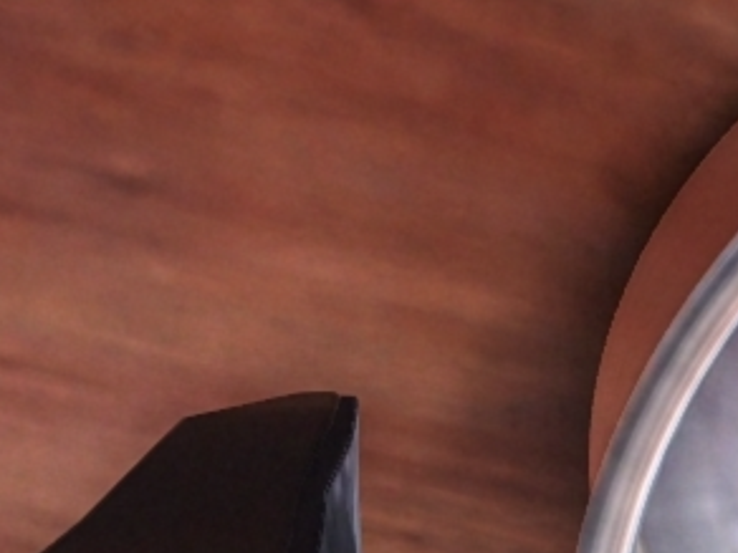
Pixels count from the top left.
1. Is the spot at [706, 486] nearer than 20 cm to the camera or not?
a. No b. Yes
b
2. What distance is the spot at [314, 132] from the camera at?
a. 8.7 cm b. 4.6 cm c. 2.4 cm d. 1.3 cm
a
3. In this picture, how far from the camera is the spot at [307, 155]?
a. 8.8 cm b. 6.1 cm c. 18.4 cm d. 12.7 cm
a
4. Taking 21 cm as the threshold, is the spot at [526, 311] beyond it from the camera?
a. Yes b. No
b
